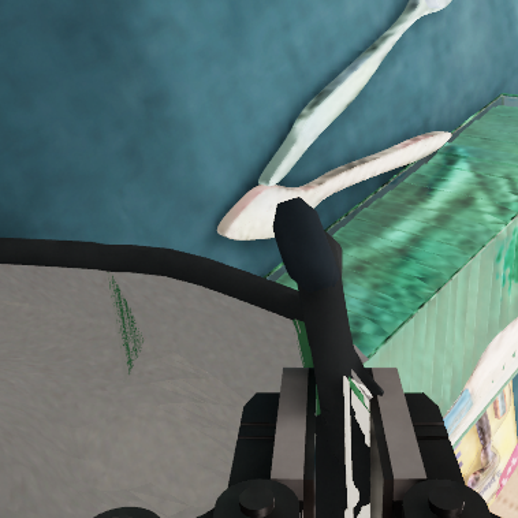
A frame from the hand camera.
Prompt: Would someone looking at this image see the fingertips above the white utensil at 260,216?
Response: No.

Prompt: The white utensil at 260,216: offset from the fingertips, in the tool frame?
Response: Move 2.9 cm to the left, 1.8 cm down and 19.5 cm forward.

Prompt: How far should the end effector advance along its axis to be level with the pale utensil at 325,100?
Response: The pale utensil at 325,100 is 22.7 cm ahead.

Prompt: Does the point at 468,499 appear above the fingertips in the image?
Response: No.

